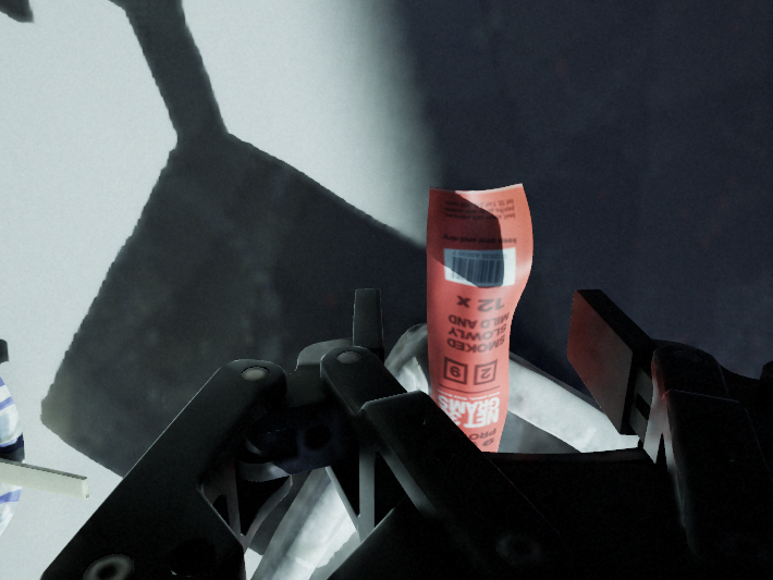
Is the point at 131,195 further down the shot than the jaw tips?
No.
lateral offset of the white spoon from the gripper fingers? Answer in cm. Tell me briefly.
I'd say 18 centimeters to the left.
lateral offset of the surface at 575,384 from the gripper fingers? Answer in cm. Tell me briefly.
I'd say 8 centimeters to the right.
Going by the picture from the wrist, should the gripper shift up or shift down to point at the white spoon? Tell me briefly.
Down.
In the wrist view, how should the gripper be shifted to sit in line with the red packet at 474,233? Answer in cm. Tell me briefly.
Move 0 centimeters to the right and 2 centimeters up.
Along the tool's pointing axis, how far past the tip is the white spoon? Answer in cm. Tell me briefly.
The white spoon: 7 centimeters.
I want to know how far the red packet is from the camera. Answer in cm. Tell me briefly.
It's about 18 centimeters away.
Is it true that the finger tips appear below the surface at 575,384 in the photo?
No.
